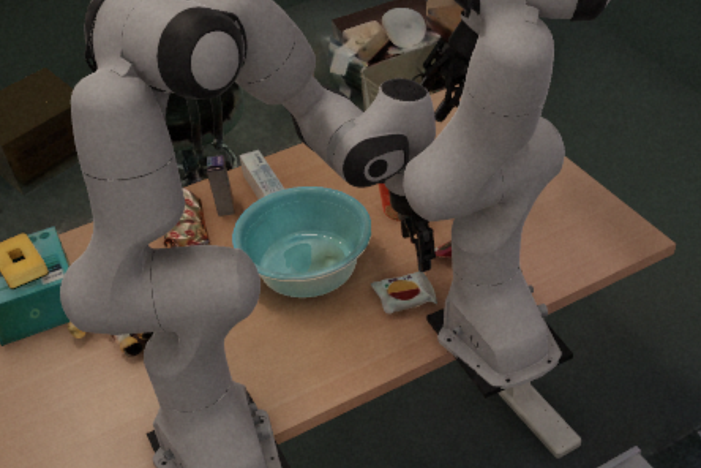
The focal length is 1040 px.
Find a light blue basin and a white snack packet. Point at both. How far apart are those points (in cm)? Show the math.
Light blue basin: at (292, 222), depth ~ 194.2 cm
White snack packet: at (401, 299), depth ~ 181.4 cm
Gap in the image plane ~ 26.1 cm
Depth gap = 194.2 - 181.4 = 12.8 cm
Straight-line distance = sqrt(gap in the image plane**2 + depth gap**2) = sqrt(26.1**2 + 12.8**2) = 29.1 cm
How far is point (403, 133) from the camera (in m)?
1.559
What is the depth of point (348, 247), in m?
1.935
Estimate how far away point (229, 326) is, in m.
1.396
